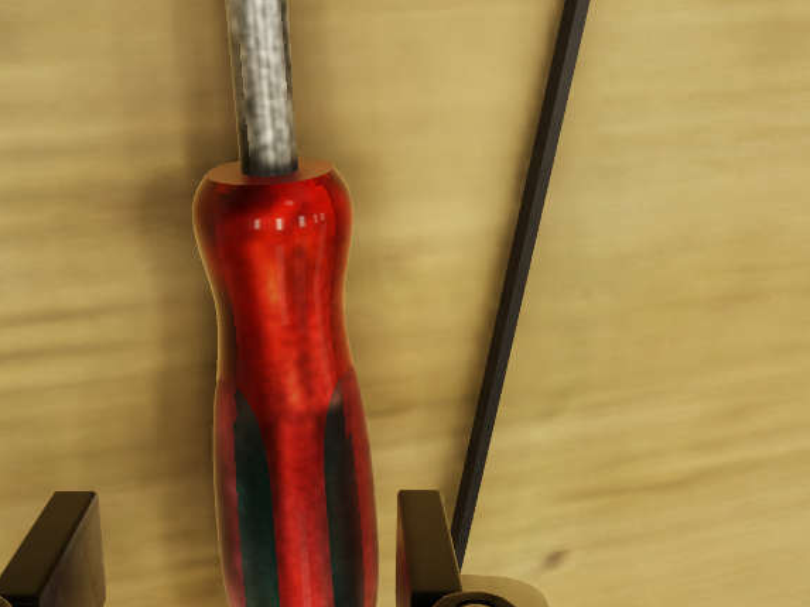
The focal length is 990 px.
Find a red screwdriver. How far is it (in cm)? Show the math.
Location: (283, 370)
Endpoints: (206, 272), (347, 261)
Size in the image = √((347 − 206)² + (272 − 261)²) = 141 px
Actual size ≈ 2.5 cm
Distance = focal length × actual size / size in the image = 990 × 2.5 / 141 = 17.6 cm
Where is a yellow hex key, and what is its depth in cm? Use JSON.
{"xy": [468, 503], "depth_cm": 22.9}
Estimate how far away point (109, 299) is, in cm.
19.1
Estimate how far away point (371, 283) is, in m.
0.20
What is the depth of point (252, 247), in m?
0.17
